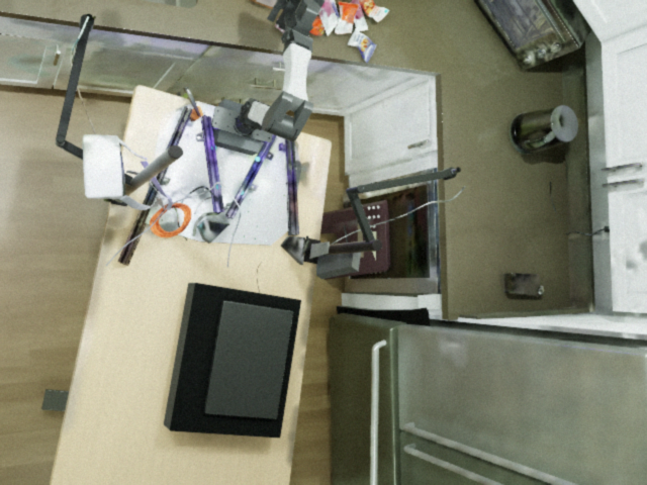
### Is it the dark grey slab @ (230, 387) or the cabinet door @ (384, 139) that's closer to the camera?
the dark grey slab

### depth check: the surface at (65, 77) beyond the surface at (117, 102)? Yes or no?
no

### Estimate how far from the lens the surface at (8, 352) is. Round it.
approximately 2.6 m

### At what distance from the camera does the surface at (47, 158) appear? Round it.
approximately 2.7 m

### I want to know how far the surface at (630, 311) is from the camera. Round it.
approximately 2.1 m

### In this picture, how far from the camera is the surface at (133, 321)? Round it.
approximately 2.0 m

